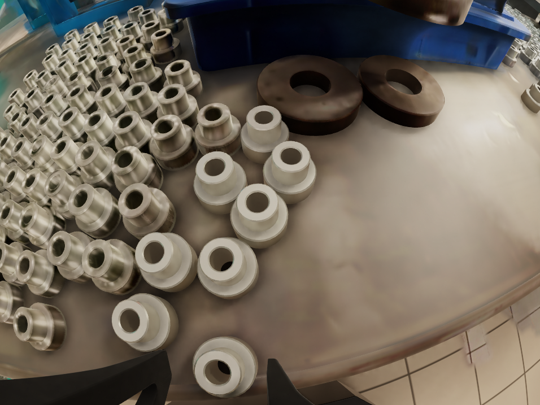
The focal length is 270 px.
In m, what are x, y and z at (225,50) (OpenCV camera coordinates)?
(-0.035, -0.120, 0.190)

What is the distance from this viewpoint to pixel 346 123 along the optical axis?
17.2 centimetres

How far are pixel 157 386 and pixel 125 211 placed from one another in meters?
0.083

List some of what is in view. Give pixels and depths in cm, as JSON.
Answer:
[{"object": "steel bush", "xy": [171, 48], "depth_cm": 20.8}, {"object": "brown steel ring", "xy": [388, 107], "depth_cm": 17.0}]

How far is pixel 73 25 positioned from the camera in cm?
28.3

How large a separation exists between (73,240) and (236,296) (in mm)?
94

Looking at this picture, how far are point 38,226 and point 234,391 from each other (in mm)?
148

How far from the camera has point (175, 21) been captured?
0.234 m

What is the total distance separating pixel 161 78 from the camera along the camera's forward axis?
0.193 meters

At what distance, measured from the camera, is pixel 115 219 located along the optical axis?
145 millimetres

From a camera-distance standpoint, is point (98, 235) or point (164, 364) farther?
point (98, 235)

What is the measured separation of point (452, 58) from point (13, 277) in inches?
16.80

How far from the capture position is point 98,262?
12.1 centimetres

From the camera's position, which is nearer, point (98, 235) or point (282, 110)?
point (98, 235)

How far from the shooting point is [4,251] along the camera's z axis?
0.113m

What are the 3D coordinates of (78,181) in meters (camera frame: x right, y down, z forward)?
(-0.126, -0.014, 0.148)

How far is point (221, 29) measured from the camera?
172mm

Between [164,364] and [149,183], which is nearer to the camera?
[164,364]
